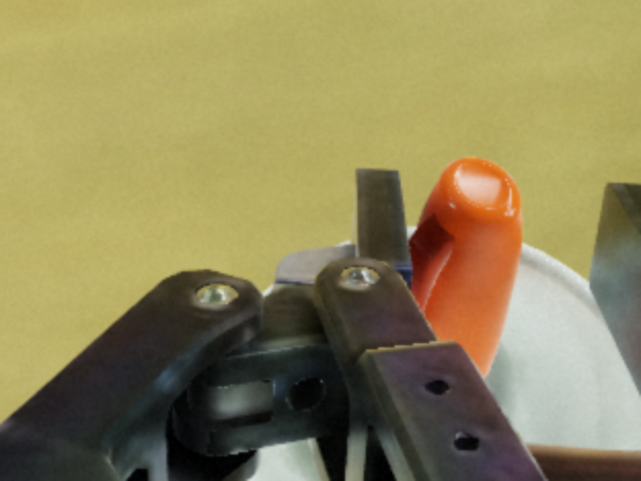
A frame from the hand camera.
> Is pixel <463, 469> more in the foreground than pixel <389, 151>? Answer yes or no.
Yes.
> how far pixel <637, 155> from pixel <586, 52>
3 centimeters.
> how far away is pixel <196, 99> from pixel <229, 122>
1 centimeter.
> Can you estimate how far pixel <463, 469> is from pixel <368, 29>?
20 centimeters.
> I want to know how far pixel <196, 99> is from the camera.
27 centimeters.
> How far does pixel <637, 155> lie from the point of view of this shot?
27 centimeters.
